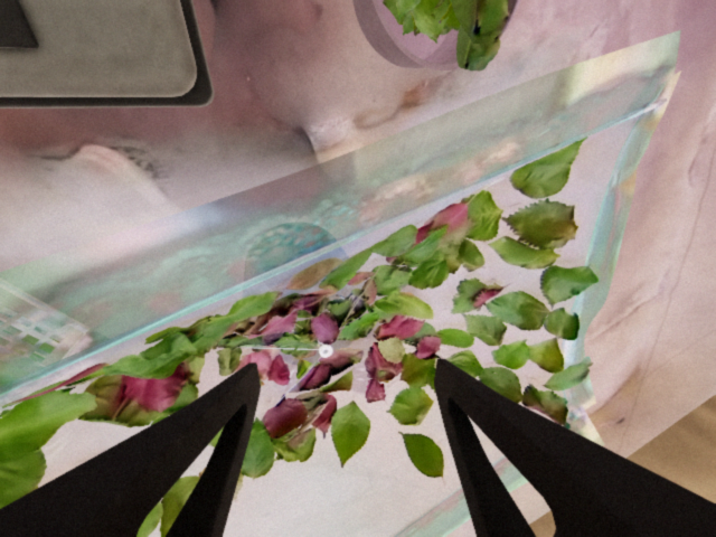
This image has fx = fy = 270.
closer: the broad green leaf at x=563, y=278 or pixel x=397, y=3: broad green leaf at x=563, y=278
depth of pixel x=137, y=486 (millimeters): 48
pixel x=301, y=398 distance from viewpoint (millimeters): 470
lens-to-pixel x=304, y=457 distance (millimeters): 448
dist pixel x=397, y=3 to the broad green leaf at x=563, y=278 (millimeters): 489
